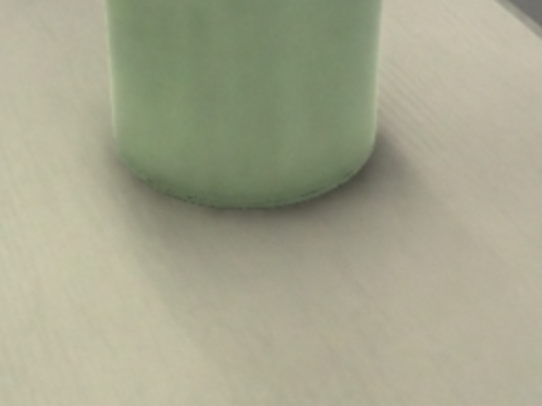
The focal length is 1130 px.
**quick q: the light green cylindrical container at pixel (263, 11) under 20 cm from the cam?
[1] Yes [2] No**
2

**Which is nearer to us in this shot, the point at (474, 179) or the point at (502, 333)?
[1] the point at (474, 179) [2] the point at (502, 333)**
2

**What's the length of the vector from the point at (474, 179) to the light green cylindrical container at pixel (263, 11)?
[1] 8 cm [2] 12 cm**
2

**What distance is the point at (21, 267) from the camera at?
[1] 10 cm [2] 5 cm [3] 20 cm [4] 40 cm**
4

